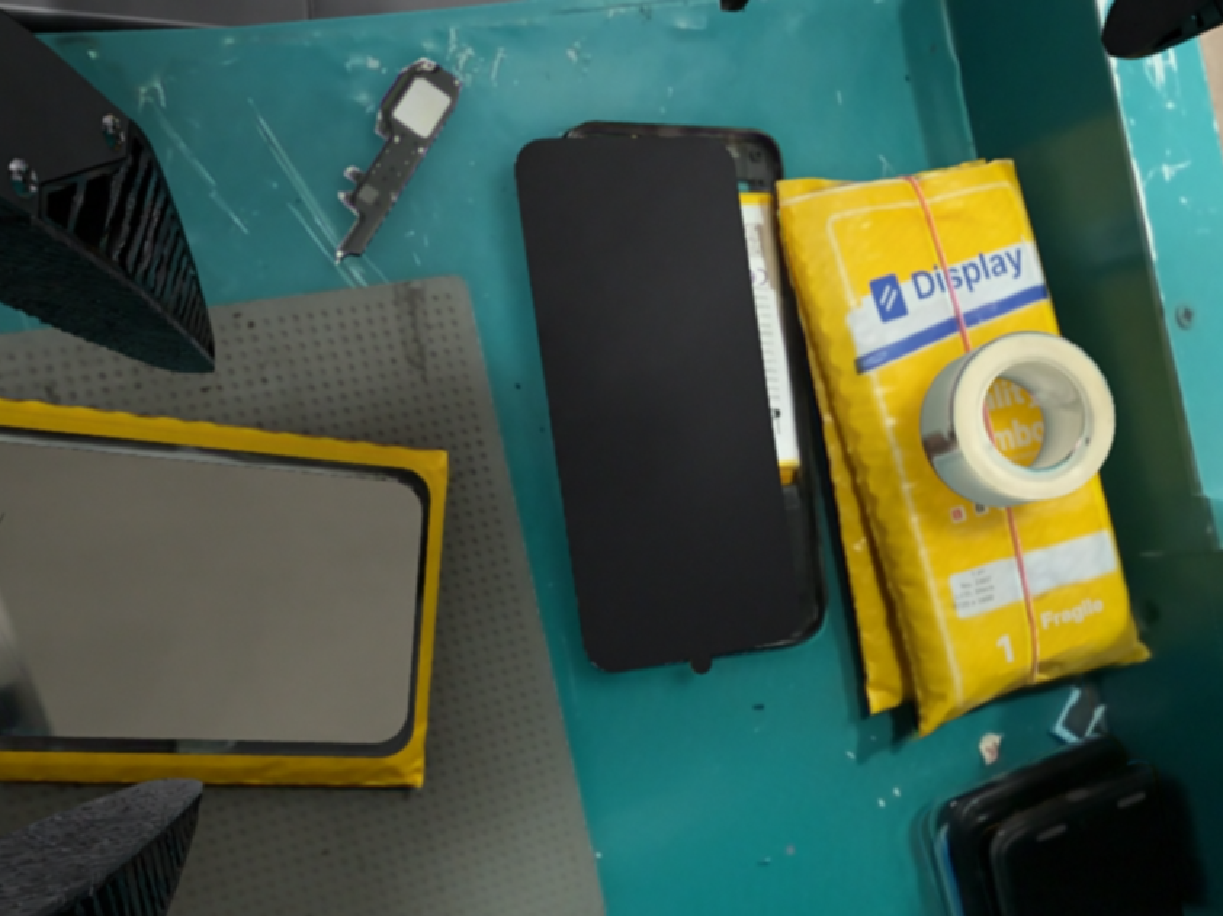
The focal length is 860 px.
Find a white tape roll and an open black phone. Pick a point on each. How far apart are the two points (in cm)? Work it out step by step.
White tape roll: pixel (1043, 370), depth ≈ 25.0 cm
Open black phone: pixel (742, 145), depth ≈ 27.1 cm
Difference in the image plane ≈ 11.3 cm
Depth difference = 27.1 − 25.0 = 2.1 cm
Total distance = √(difference in the image plane² + depth difference²) = √(11.3² + 2.1²) = 11.5 cm
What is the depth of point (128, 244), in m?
0.135
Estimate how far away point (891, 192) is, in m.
0.269
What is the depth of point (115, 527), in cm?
20.9
